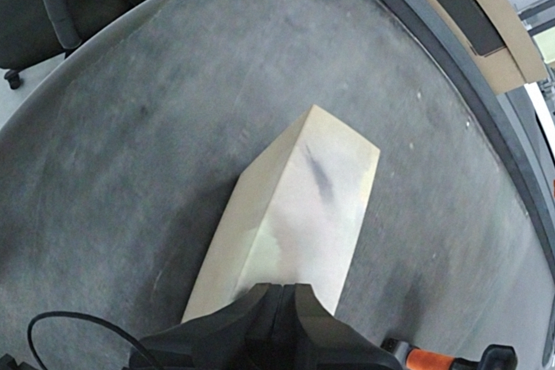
Q1. left/right distance from the fingertips to the point at [310, 22]
[m] Positive means right.
A1. +0.014

Q2. left/right distance from the fingertips to the point at [58, 155]
[m] Count right as positive.
A2. -0.219

Q3. left/right distance from the fingertips to the point at [270, 208]
[m] Positive means right.
A3. -0.007

